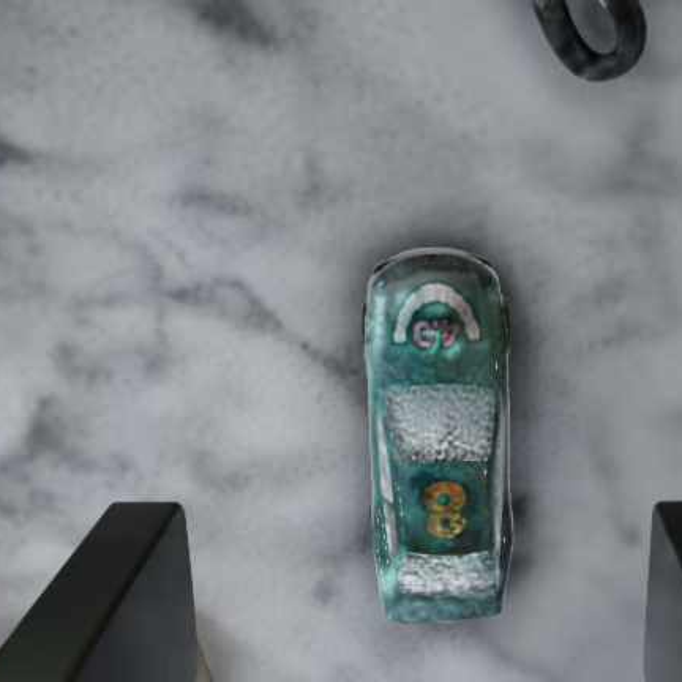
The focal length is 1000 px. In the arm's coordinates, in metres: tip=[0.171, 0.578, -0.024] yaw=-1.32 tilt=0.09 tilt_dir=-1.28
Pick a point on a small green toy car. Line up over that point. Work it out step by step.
Small green toy car: pixel (423, 461)
Spot straight below the gripper: (401, 379)
Error right in the image ≈ 0.003 m
Error up in the image ≈ -0.013 m
Image right, in the arm's axes = (cos(yaw), sin(yaw)) = (cos(-1.32), sin(-1.32)) = (0.248, -0.969)
Image up, in the arm's axes = (-sin(yaw), cos(yaw)) = (0.969, 0.248)
Move = error right × image right + error up × image up = 0.003 × (0.248, -0.969) + (-0.013) × (0.969, 0.248) = (-0.012, -0.006) m
Target = tip + move = (0.171, 0.578) + (-0.012, -0.006) = (0.159, 0.572) m
Distance to move = √((-0.012)² + (-0.006)²) = 0.013 m
Lined up already (within 0.02 m)? 0.013 < 0.02, so yes
